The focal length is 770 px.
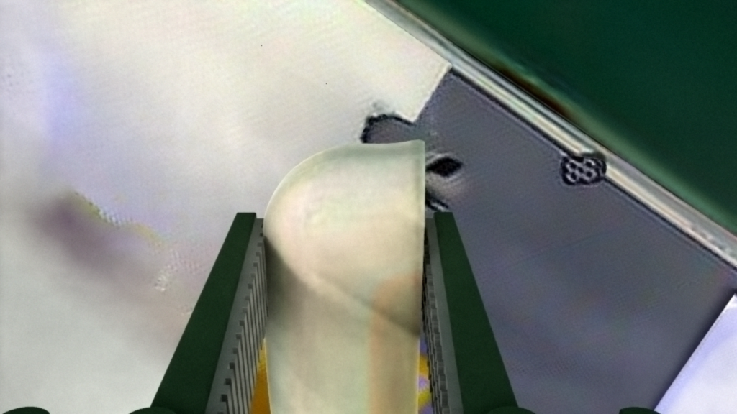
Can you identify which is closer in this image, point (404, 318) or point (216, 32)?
point (404, 318)

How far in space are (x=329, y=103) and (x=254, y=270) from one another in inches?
6.49

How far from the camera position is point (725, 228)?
1.147 feet

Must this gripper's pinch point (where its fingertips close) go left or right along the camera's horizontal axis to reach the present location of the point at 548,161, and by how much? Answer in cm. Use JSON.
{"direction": "right", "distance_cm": 8.4}

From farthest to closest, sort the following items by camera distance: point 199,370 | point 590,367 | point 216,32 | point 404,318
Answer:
point 590,367 → point 216,32 → point 404,318 → point 199,370

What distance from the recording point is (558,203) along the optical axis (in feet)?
1.12

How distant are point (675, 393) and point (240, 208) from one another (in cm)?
23.2

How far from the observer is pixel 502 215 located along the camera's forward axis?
343 mm

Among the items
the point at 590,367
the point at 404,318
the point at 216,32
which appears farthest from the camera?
the point at 590,367

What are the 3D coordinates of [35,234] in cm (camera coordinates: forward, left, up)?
(34.5, 15.0, -1.2)

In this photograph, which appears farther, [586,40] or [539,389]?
[539,389]

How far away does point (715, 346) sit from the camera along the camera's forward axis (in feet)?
1.21

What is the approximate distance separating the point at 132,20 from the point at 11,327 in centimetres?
16.3

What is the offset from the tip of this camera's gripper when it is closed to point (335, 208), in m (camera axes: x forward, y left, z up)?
(-0.024, 0.002, 0.012)

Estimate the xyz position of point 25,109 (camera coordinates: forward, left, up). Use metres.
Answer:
(0.321, 0.144, 0.041)

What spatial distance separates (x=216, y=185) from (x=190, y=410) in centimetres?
21.5

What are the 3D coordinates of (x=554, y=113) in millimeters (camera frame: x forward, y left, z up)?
(325, -79, 40)

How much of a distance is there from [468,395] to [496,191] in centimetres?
21.4

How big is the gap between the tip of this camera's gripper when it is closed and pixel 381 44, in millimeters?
144

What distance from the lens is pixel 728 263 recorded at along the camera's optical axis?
0.35 metres

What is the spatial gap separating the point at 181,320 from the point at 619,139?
21.7 centimetres

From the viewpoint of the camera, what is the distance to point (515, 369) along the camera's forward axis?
1.236 feet

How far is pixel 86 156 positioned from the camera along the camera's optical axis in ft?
1.08

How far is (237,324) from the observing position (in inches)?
5.91

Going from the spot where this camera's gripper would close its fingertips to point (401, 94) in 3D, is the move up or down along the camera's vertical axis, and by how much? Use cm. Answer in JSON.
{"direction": "up", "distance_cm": 6.0}

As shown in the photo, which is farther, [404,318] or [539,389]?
[539,389]

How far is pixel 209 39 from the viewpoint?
0.31 m
